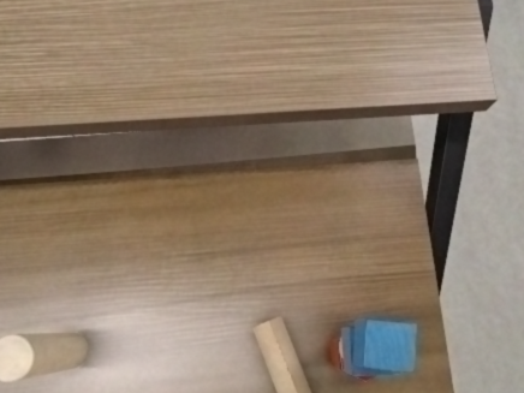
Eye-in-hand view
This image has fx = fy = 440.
To pick up the blue cube located at [388, 335], how wide is it across? Tell me briefly.
Around 36 millimeters, I'd say.
Of the plain wooden triangular prism and the blue cube located at [388, 335], which lies nearer to the camera? Answer in a sentence.
The nearer one is the blue cube.
